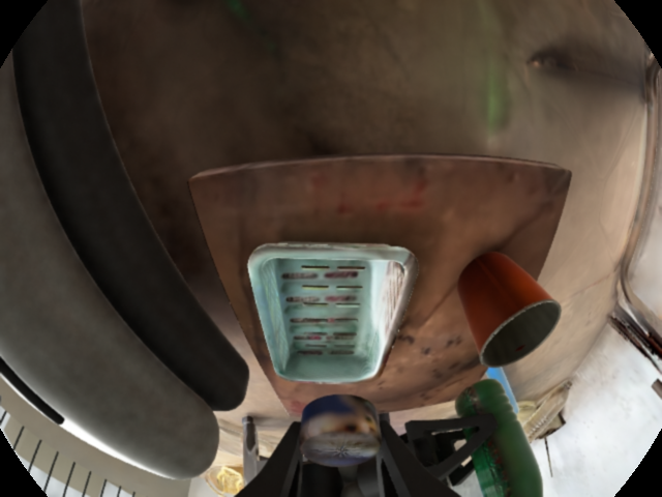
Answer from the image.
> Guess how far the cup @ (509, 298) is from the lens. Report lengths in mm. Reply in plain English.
Around 124 mm.
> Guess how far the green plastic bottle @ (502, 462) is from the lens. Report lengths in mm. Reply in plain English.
Around 120 mm.
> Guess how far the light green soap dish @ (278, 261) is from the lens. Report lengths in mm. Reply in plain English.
Around 167 mm.
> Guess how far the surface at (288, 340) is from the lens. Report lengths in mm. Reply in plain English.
Around 205 mm.
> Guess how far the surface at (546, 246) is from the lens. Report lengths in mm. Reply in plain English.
Around 167 mm.
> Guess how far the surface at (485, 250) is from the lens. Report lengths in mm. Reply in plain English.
Around 168 mm.
